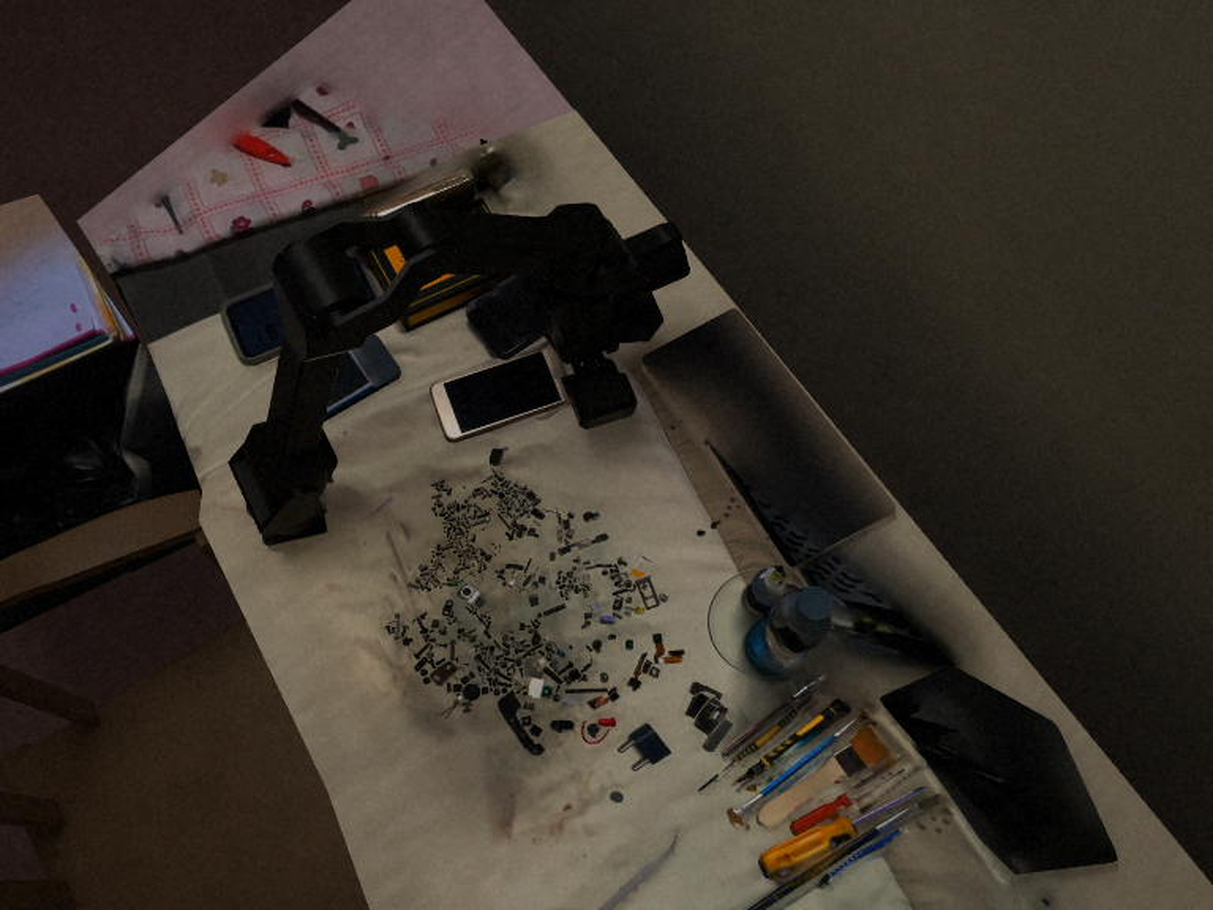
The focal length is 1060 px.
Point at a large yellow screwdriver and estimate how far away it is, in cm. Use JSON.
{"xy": [817, 838], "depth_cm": 98.4}
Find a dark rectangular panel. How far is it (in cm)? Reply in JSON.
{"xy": [747, 387], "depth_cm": 116.7}
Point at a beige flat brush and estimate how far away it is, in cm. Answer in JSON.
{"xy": [864, 757], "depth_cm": 102.9}
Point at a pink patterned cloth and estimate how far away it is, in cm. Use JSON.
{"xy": [338, 119], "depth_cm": 130.7}
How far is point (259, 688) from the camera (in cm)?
133.7
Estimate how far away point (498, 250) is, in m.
0.839
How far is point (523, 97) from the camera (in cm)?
133.0
